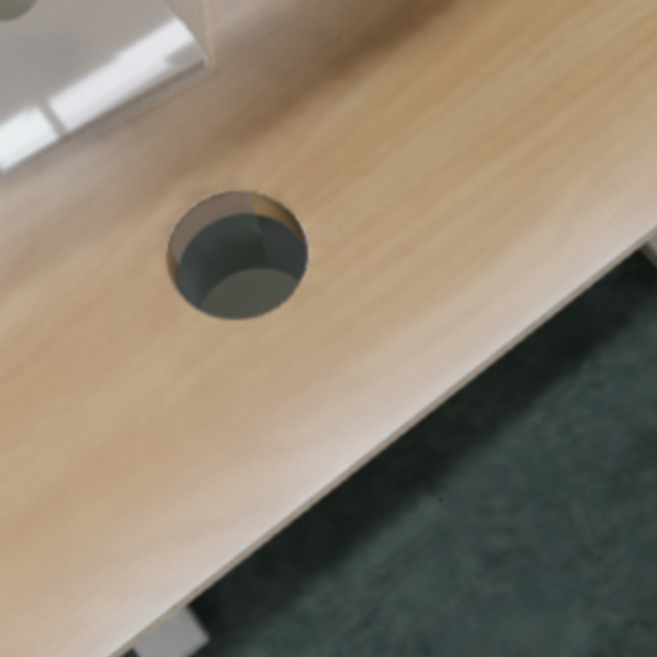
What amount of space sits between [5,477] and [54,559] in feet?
0.104

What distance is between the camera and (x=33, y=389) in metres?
0.274

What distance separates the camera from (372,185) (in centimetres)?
29.8

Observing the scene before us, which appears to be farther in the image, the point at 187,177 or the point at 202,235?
the point at 202,235

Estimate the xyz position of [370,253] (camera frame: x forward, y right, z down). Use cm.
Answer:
(28.9, 1.5, -2.7)

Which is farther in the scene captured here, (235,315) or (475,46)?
(235,315)

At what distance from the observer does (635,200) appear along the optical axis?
29.5cm

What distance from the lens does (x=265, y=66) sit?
31.5 cm

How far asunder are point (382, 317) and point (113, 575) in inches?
4.76

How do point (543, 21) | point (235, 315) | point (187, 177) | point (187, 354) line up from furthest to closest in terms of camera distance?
point (235, 315) → point (543, 21) → point (187, 177) → point (187, 354)

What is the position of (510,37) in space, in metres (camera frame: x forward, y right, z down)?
(0.318, 0.072, -0.114)

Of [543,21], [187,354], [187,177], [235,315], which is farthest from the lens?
[235,315]

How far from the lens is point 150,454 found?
26.7 cm

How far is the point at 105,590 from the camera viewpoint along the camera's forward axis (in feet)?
0.831

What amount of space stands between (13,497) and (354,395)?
11.4 centimetres

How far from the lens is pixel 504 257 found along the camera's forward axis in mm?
288

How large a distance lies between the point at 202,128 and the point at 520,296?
0.437 feet

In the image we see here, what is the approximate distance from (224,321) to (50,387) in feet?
0.202

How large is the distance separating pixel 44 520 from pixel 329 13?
216mm

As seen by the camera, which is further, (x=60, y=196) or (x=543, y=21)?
(x=543, y=21)

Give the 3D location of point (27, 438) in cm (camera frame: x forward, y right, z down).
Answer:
(26.9, -9.8, 3.6)

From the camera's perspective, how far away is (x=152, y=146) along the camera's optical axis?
11.96 inches

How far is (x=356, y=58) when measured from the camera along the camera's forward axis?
0.316 meters
